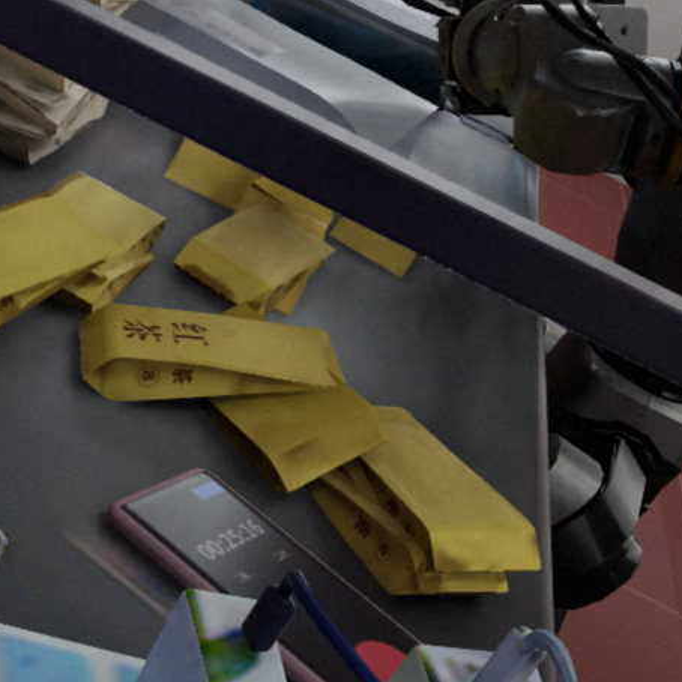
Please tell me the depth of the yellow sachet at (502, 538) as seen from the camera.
Approximately 668 millimeters.
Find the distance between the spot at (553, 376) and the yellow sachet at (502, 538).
Approximately 507 millimeters.
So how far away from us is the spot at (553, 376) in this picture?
Approximately 1164 millimeters.
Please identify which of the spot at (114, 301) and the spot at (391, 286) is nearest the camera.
The spot at (114, 301).
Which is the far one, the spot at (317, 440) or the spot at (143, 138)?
The spot at (143, 138).
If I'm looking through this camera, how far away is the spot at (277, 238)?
Approximately 901 millimeters.
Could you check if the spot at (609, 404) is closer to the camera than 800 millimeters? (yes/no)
No.
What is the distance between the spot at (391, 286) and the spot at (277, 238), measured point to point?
Approximately 120 millimeters.
